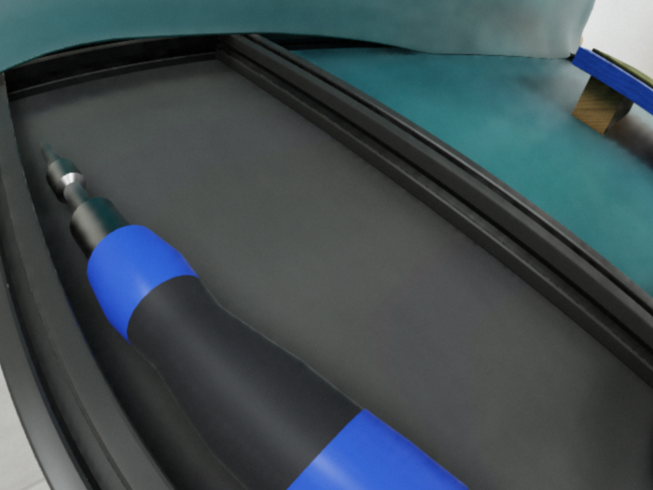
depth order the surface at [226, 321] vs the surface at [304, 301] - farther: the surface at [304, 301]
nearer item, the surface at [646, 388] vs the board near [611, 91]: the surface at [646, 388]
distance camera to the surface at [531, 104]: 13 in
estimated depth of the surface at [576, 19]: 29 in
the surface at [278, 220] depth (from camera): 5 in
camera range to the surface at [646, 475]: 3 in
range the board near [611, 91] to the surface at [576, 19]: 26 in
